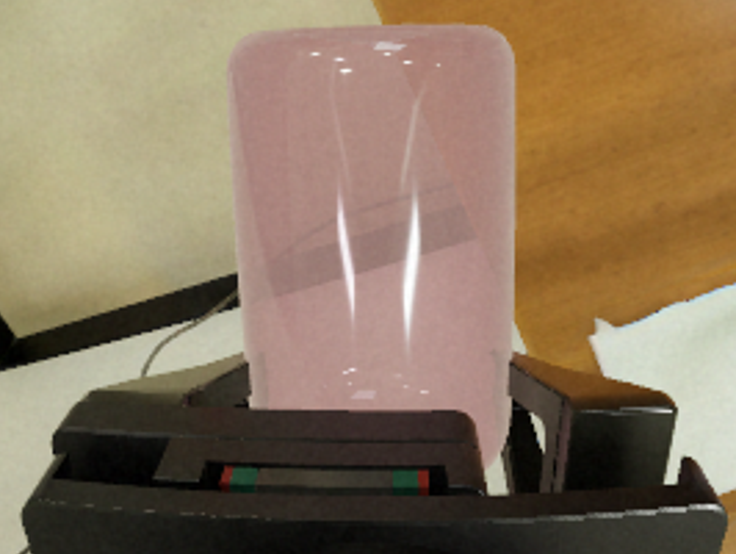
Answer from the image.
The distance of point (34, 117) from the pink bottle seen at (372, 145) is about 47 in.
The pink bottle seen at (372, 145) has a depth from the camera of 6 in.
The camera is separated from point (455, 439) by 5 in.
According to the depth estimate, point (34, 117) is 47 in from the camera.
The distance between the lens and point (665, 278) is 14 in.
